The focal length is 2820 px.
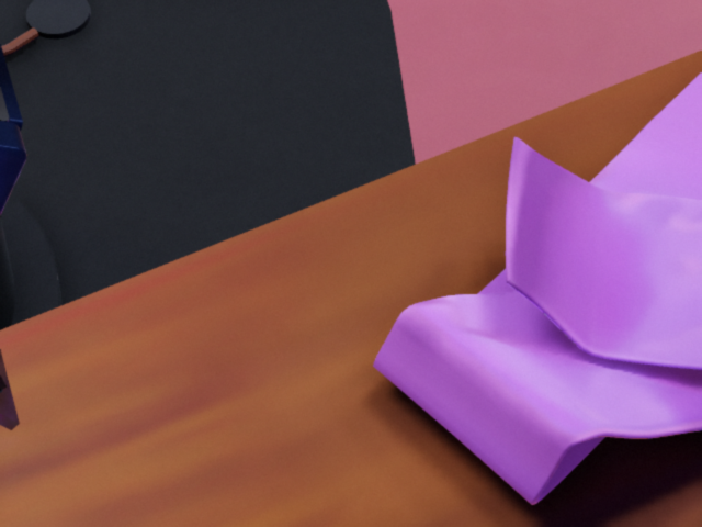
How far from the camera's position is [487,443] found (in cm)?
58.1

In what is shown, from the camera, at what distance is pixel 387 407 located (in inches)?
23.96

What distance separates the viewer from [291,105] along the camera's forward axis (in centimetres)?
118.1

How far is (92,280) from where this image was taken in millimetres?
1119

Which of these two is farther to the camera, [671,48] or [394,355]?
[671,48]

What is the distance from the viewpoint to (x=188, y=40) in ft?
3.98

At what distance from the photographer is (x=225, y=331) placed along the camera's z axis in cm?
62.7

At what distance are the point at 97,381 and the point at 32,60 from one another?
0.61 meters

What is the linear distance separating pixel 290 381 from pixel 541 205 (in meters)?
0.07

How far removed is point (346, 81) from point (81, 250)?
14.0cm

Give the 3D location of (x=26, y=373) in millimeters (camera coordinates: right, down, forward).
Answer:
(-71, 24, 621)

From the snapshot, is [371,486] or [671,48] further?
[671,48]

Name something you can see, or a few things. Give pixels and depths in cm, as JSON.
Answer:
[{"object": "purple band", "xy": [567, 240], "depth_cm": 60.9}]

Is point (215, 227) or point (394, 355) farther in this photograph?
point (215, 227)

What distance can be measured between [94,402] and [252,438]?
37mm

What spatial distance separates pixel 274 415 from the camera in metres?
0.61

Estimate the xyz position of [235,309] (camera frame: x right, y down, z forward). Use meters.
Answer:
(-0.026, 0.010, 0.631)

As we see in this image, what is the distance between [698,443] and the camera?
59.7cm
